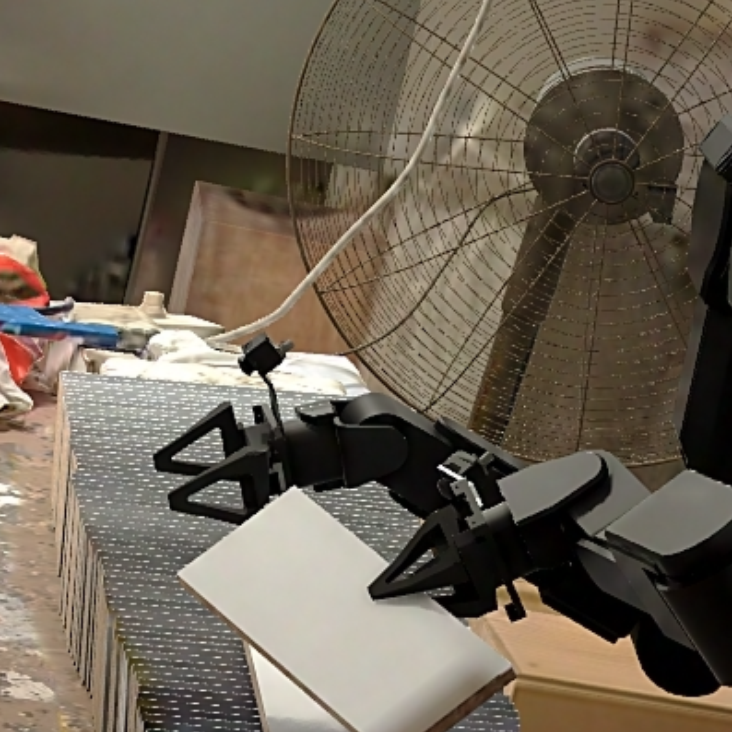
**Question:** Tell me the distance from the viewpoint to the white board at 271,592.
**Answer:** About 14.2 feet.

**Question:** The spot at pixel 710,631 or the spot at pixel 146,555: which one is farther away from the camera?
**Answer:** The spot at pixel 146,555.

**Question:** The spot at pixel 109,347 closer than 10 feet to the lens?
**Answer:** No.

